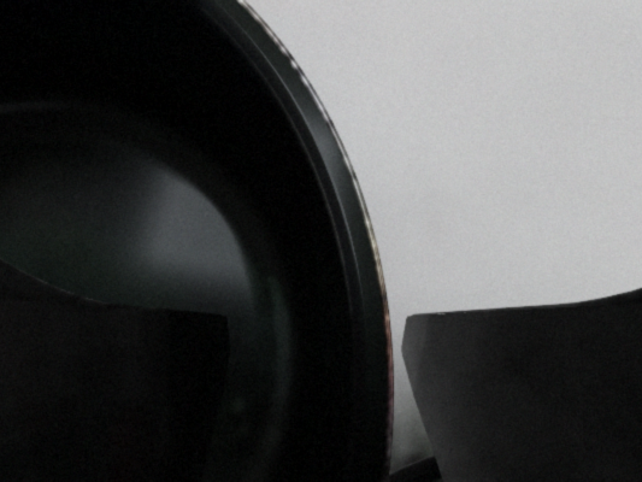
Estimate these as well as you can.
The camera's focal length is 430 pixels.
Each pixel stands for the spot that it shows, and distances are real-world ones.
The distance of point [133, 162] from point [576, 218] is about 160 mm.
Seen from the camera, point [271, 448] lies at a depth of 135 mm.
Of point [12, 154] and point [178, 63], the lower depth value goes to point [178, 63].
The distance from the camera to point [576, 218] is 161 mm.
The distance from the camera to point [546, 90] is 169 mm.
